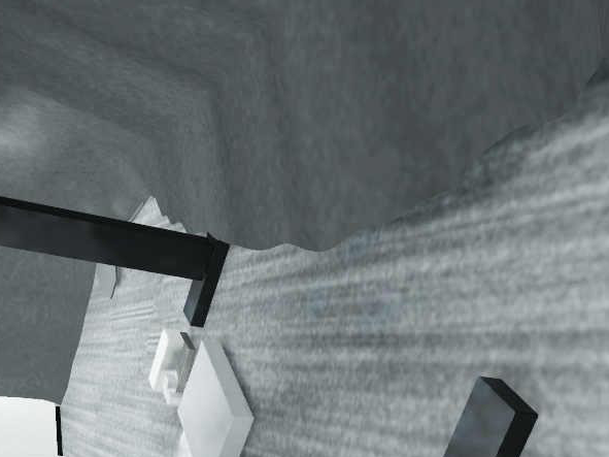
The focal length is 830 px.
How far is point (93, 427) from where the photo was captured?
95.78 inches

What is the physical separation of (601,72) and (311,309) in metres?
0.62

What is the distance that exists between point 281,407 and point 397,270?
365 millimetres

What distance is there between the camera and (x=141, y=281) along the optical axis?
225.8 cm

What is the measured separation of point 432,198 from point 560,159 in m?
0.23

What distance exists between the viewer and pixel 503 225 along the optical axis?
0.94 metres

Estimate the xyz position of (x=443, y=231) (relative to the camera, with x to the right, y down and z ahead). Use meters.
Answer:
(0.172, 0.004, 1.036)

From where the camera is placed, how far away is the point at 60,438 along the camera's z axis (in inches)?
109.63

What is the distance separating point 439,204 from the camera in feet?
3.46

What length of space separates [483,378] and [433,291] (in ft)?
0.58

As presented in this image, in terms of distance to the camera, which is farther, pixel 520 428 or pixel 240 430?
pixel 240 430

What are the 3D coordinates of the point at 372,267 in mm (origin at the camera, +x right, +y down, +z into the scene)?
(95, 55, 1173)

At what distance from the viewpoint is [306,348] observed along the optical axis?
130.6 cm

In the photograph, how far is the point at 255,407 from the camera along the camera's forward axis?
143.7 centimetres

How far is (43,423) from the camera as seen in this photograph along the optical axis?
2.80 meters

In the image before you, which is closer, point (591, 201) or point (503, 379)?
point (591, 201)

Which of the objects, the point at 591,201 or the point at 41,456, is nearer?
the point at 591,201
